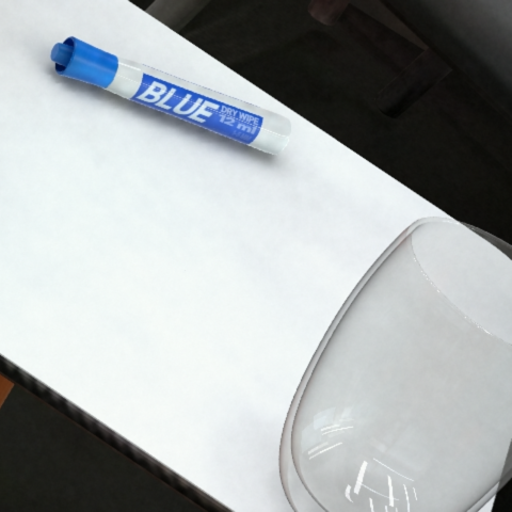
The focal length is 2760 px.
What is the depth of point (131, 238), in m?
1.137
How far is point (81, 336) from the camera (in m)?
1.051
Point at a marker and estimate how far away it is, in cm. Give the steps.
Pixel: (129, 78)
Edge pixels: (193, 123), (206, 87)
Apparent size = sqrt((206 - 193)^2 + (123 - 87)^2) = 38 px
Actual size: about 1.7 cm
Distance = focal length * actual size / apparent size = 2760 * 1.7 / 38 = 123.5 cm
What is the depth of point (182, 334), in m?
1.094
